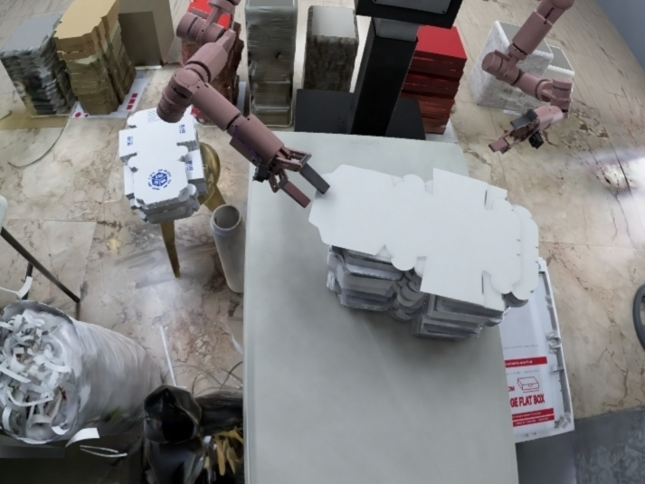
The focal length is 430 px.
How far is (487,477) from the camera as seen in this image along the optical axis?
80.7 cm

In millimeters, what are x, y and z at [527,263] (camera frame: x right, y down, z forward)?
(383, 39, 733)

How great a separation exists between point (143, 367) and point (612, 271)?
7.601ft

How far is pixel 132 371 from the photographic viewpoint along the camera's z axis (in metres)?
1.23

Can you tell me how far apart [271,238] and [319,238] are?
0.12 metres

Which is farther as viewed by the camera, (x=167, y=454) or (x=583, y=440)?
(x=583, y=440)

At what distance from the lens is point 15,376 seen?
0.84 meters

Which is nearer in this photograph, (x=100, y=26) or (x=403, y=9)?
(x=403, y=9)

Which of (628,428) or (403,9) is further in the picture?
(628,428)

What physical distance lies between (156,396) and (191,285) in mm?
789

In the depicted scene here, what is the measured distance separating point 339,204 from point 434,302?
25.3 centimetres

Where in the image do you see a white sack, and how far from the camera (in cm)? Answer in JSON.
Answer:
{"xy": [92, 380], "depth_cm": 94.9}

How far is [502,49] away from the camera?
6.528 ft

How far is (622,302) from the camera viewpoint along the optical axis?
74.14 inches

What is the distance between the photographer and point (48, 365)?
0.85 meters

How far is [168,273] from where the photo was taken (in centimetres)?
171.9

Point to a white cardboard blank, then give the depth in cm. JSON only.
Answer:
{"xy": [364, 217], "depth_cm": 74.0}

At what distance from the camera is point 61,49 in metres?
1.65

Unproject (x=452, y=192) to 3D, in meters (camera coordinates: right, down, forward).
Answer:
(0.248, -0.096, 0.783)
